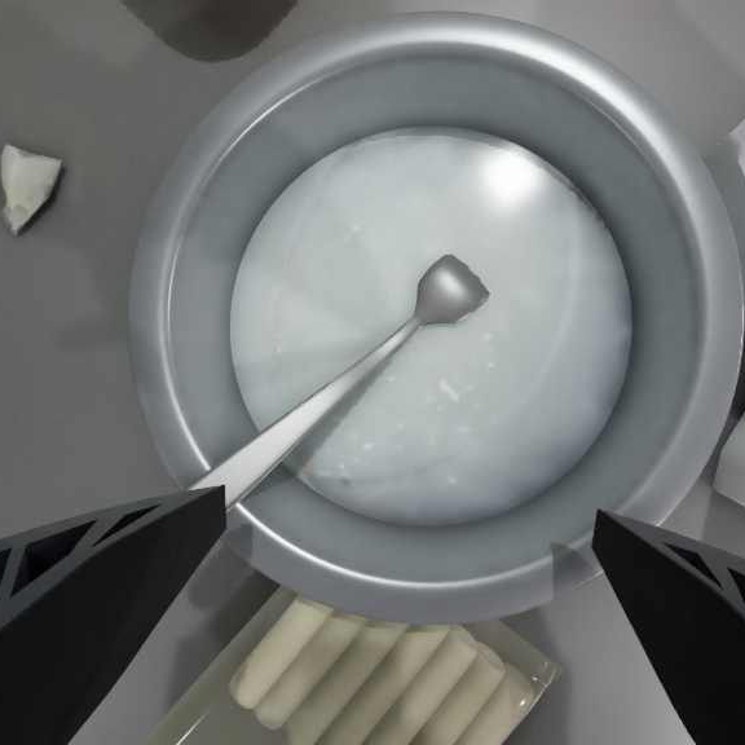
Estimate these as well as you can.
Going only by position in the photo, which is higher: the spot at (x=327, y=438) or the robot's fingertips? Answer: The spot at (x=327, y=438)
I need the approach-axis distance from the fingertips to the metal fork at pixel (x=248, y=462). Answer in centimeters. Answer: 3.6
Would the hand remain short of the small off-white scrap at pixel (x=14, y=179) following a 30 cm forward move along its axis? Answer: No
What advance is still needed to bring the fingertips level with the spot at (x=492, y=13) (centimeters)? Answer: 14.3
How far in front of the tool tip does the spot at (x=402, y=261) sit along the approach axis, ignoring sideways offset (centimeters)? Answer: 7.7
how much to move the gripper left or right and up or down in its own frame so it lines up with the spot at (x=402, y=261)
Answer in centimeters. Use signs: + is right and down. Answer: [-0.4, -6.4]
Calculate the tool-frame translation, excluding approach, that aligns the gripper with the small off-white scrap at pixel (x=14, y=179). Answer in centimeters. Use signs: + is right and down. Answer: [-18.2, -10.0]
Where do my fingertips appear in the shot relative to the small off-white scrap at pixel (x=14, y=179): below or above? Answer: Below
